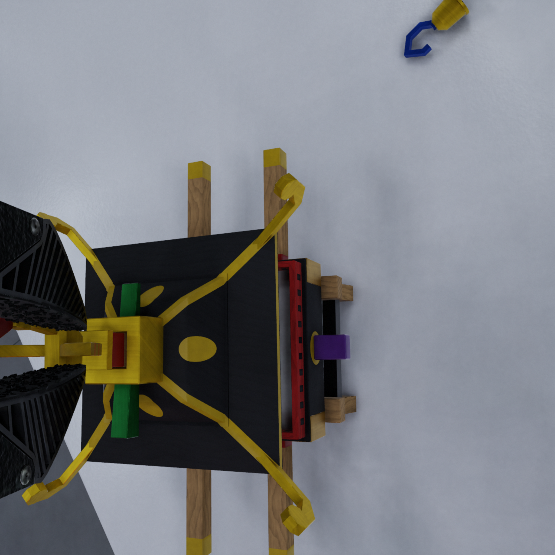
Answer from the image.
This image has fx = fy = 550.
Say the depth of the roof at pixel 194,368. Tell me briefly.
28 centimetres, roughly.
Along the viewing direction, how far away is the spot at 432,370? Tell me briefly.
Close to 40 centimetres.
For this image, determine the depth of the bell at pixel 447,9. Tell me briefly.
Depth: 40 centimetres.
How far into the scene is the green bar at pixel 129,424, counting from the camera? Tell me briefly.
About 26 centimetres from the camera.
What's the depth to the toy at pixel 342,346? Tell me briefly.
About 35 centimetres from the camera.
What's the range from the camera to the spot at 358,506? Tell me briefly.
Depth: 40 centimetres.
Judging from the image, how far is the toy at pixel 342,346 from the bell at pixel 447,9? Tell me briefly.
It's about 26 centimetres.
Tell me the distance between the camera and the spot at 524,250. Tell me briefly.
It's 38 centimetres away.
